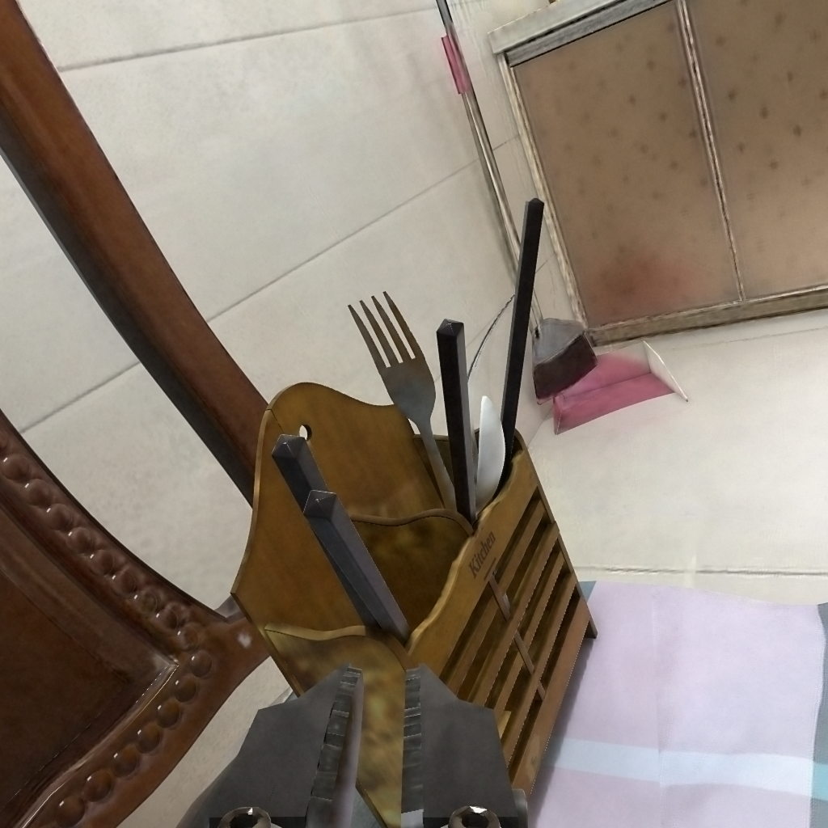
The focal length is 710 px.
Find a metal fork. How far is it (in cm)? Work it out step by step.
Pixel: (407, 379)
Opposite edges: (398, 409), (435, 392)
Apparent size = sqrt((435 - 398)^2 + (409 - 392)^2) = 41 px
Actual size ≈ 2.2 cm
Distance = focal length * actual size / apparent size = 710 * 2.2 / 41 = 38.1 cm
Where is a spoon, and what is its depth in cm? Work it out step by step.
Pixel: (495, 462)
Opposite edges: (489, 501), (494, 406)
Apparent size = sqrt((494 - 489)^2 + (501 - 406)^2) = 95 px
Actual size ≈ 4.4 cm
Distance = focal length * actual size / apparent size = 710 * 4.4 / 95 = 32.9 cm
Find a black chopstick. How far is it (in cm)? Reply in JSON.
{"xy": [365, 578], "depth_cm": 20.1}
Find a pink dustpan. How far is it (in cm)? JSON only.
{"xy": [609, 387], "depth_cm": 167.8}
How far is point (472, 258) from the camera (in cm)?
145.6
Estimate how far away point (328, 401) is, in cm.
32.5
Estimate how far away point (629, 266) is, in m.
1.745
